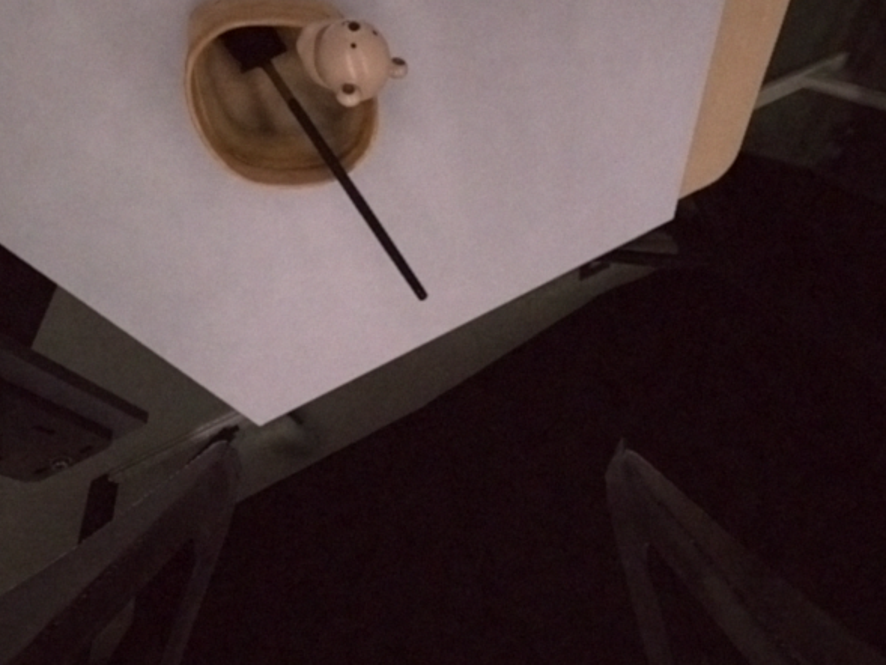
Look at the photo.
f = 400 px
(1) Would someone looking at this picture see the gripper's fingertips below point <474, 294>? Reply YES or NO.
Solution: YES.
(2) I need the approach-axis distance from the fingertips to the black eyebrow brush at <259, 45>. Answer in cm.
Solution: 16.1 centimetres.
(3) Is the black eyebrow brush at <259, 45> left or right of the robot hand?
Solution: Left.
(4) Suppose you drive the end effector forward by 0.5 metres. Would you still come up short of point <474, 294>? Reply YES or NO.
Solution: NO.
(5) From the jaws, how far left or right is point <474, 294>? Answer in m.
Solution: Right: 0.035 metres.
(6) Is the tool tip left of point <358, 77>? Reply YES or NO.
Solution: NO.
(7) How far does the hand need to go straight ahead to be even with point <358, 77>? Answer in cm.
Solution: 10.4 centimetres.
